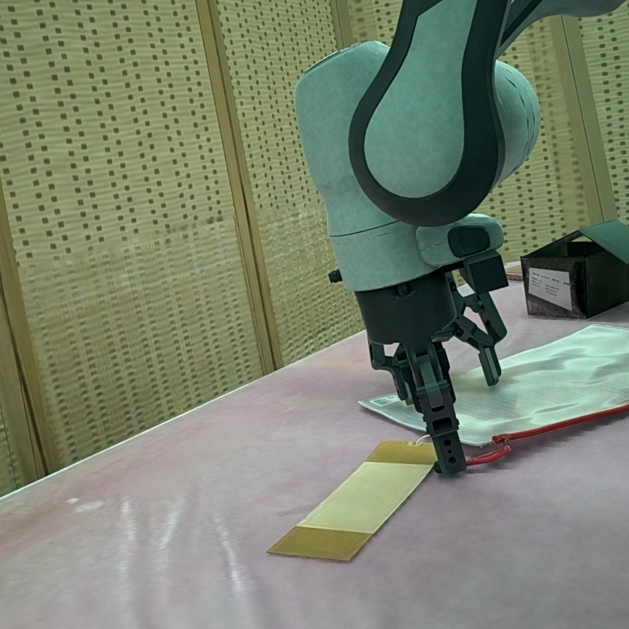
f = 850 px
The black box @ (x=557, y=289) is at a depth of 1.173m.
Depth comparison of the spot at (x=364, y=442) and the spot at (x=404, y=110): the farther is the spot at (x=364, y=442).
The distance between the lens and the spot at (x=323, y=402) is 0.984m.
